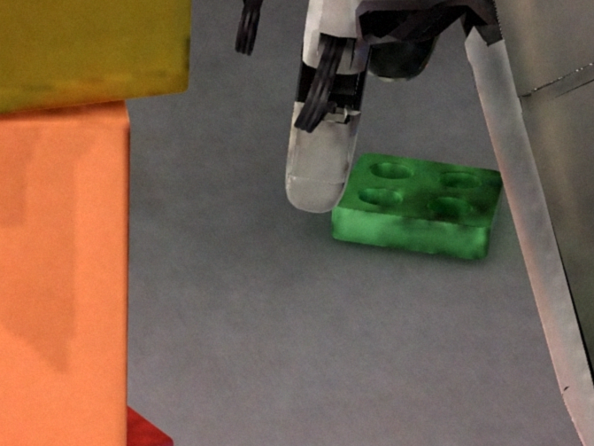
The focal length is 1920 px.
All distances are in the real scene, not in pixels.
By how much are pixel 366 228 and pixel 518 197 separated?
0.339m

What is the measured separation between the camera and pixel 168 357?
0.456 metres

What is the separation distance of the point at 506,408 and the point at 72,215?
200mm

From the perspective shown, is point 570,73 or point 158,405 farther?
point 158,405

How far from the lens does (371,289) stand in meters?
0.498

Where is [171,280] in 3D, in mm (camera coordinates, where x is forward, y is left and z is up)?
(495, 32, -15)

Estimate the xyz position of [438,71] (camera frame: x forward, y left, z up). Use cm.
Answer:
(66.0, -4.9, 5.2)

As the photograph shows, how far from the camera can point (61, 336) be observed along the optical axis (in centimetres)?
27.2

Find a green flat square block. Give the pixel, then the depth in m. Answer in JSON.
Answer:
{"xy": [392, 187], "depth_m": 0.535}

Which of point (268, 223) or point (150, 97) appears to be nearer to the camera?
point (268, 223)

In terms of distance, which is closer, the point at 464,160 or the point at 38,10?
the point at 38,10

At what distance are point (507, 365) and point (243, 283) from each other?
0.075 metres

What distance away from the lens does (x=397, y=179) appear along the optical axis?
541 millimetres

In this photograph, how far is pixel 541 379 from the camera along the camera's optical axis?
0.458m

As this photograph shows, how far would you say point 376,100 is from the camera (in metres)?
0.630

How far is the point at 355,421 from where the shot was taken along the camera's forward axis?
0.434m

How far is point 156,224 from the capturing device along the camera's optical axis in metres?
0.527

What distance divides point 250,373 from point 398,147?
15.8cm
